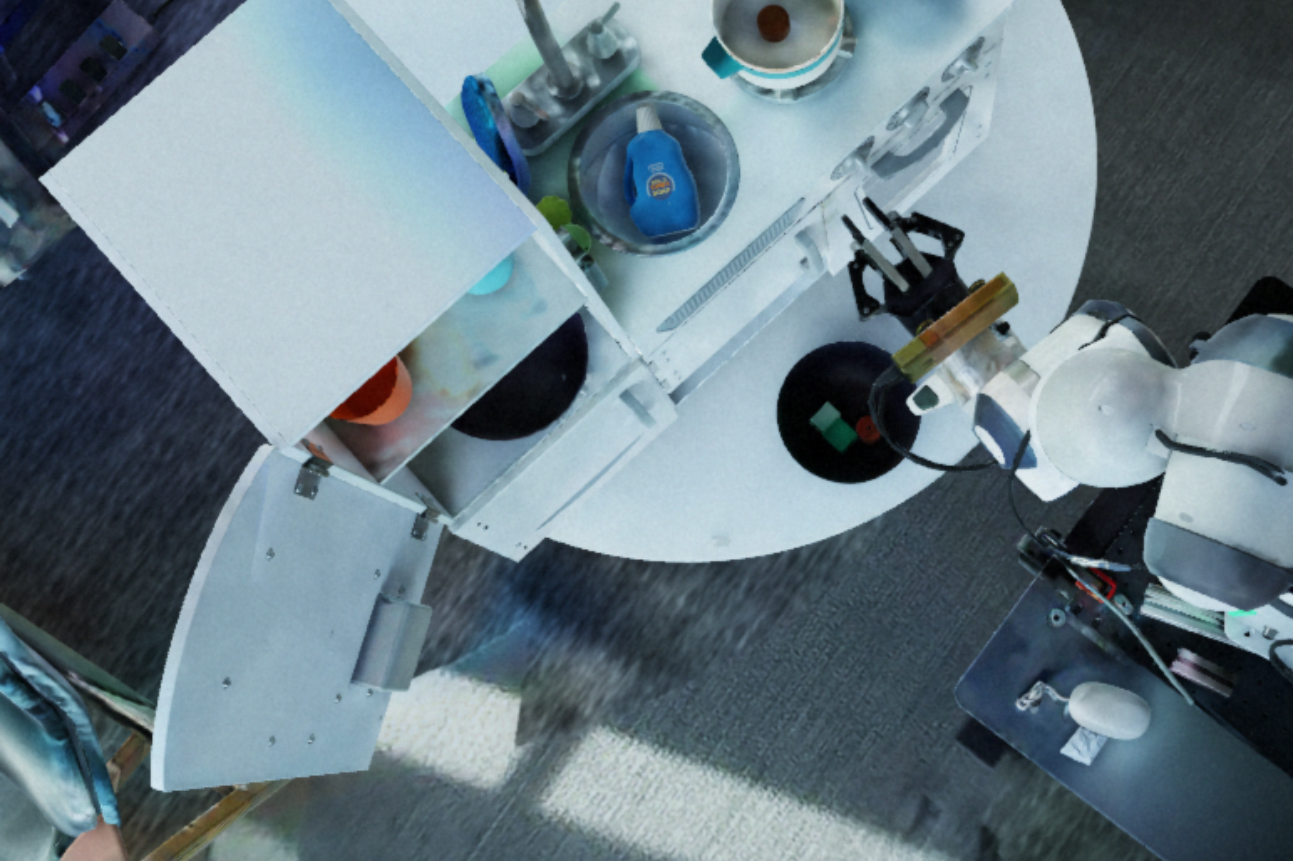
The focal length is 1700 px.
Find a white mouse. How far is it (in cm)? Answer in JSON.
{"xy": [1119, 721], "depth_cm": 181.6}
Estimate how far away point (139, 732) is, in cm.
257.2
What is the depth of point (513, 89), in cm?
164.8
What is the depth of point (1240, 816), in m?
1.827
